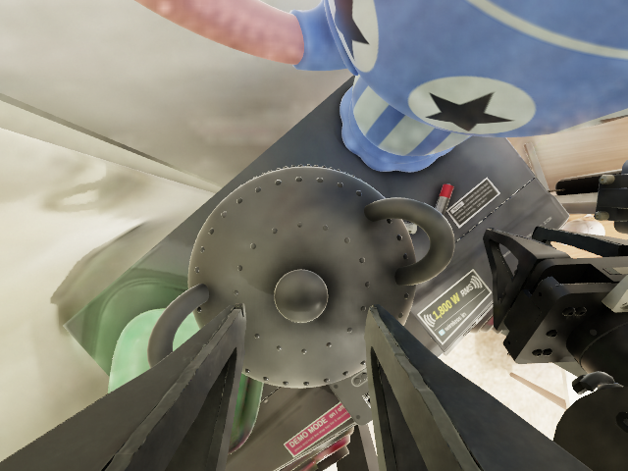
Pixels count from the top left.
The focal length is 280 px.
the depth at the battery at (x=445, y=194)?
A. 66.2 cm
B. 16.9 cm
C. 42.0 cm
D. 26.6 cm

D. 26.6 cm

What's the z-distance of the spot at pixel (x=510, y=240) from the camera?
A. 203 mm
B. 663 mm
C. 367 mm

A. 203 mm

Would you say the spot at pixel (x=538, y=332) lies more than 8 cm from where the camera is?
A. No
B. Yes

B. Yes

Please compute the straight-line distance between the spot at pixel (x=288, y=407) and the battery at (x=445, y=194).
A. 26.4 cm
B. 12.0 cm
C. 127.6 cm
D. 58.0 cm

A. 26.4 cm

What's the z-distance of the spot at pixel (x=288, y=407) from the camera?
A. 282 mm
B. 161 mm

A. 282 mm

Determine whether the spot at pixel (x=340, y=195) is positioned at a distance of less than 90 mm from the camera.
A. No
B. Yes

A. No

